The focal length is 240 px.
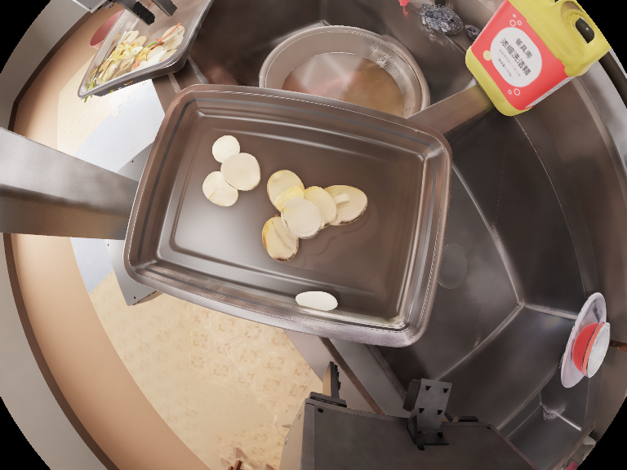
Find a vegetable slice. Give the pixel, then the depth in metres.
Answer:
(222,196), 0.259 metres

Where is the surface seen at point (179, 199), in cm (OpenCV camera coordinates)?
(-16.3, -4.3, 26.2)

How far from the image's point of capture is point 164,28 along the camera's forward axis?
0.935 ft

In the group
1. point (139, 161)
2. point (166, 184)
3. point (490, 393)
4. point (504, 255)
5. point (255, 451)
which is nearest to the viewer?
point (166, 184)

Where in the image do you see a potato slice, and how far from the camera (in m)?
[271, 237], 0.254 m

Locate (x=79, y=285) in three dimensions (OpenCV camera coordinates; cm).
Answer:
(-169.2, 36.9, 114.7)

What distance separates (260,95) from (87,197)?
47.9 cm

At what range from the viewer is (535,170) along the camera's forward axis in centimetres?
29.9

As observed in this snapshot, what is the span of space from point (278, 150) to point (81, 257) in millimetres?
1811

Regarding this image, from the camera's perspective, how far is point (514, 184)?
36.6 centimetres

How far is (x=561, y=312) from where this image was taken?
1.113ft

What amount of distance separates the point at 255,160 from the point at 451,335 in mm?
586

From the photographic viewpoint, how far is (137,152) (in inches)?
45.64

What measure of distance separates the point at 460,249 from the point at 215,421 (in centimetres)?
155.6

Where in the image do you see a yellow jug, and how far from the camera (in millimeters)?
(518, 53), 175 millimeters

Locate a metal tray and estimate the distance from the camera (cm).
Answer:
(302, 130), 27.3 cm

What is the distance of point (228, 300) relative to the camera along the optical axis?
22.5cm

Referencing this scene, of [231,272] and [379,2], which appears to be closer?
[231,272]

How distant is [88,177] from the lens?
39.4 cm

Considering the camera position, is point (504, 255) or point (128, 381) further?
point (128, 381)

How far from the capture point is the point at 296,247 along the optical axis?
25.1 centimetres
